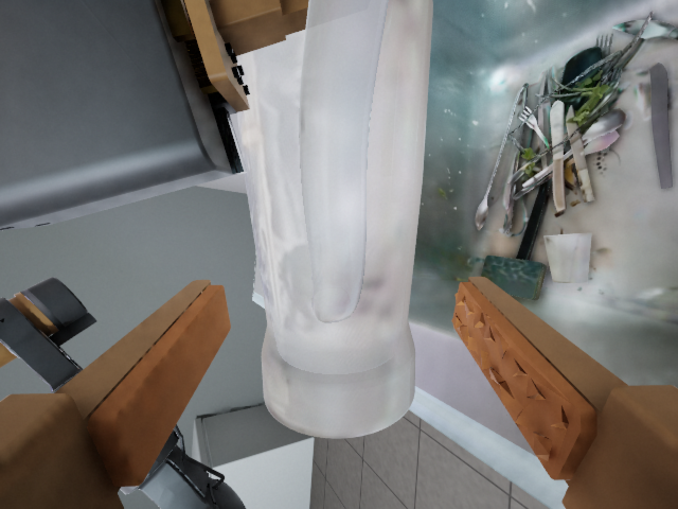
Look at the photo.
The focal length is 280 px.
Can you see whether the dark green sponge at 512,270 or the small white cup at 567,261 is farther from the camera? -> The more distant is the dark green sponge.
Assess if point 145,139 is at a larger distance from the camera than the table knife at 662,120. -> no
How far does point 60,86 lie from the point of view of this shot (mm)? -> It's 86 mm away.
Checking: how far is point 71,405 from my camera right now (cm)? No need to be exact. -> Estimated at 3 cm.
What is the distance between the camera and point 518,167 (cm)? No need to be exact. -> Close to 55 cm.
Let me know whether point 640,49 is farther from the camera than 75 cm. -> no
